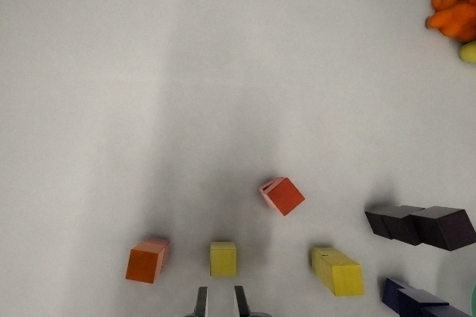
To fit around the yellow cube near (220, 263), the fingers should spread 2.6 centimeters.
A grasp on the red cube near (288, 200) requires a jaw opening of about 2.8 centimeters.
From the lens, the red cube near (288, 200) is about 20.3 centimeters away.
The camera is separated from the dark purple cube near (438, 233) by 17.5 centimeters.
